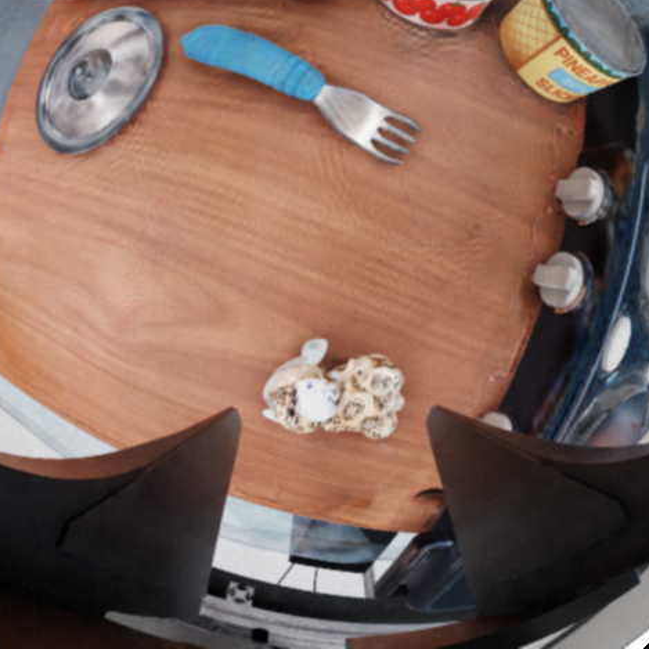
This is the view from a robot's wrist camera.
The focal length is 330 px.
Input: How much do the fingers need to go left or right to get in line with the white stove button at (619,349)? Answer in inches.
Output: right 5.7 inches
Input: what's the side-to-side gap from the fingers to the pineapple can at (554,31)
Answer in inches.
Output: right 3.9 inches
Input: How much space is there between your fingertips and the small spotted animal toy at (366,406)? Answer in inches.
Output: 0.9 inches
Input: How far to go forward till I'm level with the blue handled fork at (223,43)? Answer in inches.
Output: 3.6 inches
Input: Give the lateral move that would center the gripper on the blue handled fork at (223,43). Answer in inches.
Output: left 2.0 inches
Input: Along the gripper's forward direction, how far do the fingertips have left to the silver pot lid at (89,80)? Answer in inches.
Output: 4.1 inches
Input: Which is nearer the fingertip pads, point (317,403) or the stove knob at (568,278)?
Output: point (317,403)
Input: Left or right of the claw is the silver pot lid at (89,80)?
Output: left
